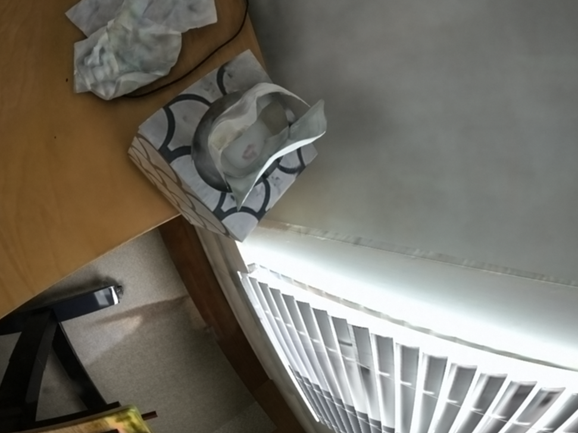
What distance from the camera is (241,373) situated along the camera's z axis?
1268 mm

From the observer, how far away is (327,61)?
11.60 inches

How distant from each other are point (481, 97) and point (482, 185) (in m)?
0.089

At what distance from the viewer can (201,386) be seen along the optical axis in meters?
1.099

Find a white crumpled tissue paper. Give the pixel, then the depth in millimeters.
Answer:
(132, 34), 183 millimeters

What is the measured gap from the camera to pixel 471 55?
16.7cm

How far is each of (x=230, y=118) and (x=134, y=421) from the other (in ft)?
1.507

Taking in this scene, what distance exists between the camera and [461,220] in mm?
248

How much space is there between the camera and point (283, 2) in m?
0.292

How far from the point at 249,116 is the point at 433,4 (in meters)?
0.222

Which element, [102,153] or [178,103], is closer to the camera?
[178,103]

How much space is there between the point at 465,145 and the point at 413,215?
0.370ft

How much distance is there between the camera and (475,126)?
0.197m

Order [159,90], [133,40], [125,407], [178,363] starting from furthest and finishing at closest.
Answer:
[178,363] → [125,407] → [159,90] → [133,40]

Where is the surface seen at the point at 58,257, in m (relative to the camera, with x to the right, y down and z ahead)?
(-0.245, 0.043, 0.198)

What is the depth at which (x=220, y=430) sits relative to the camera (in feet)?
3.848

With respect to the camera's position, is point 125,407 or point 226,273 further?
point 226,273

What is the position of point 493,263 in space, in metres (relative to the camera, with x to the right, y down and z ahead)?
(0.232, 0.052, 0.230)
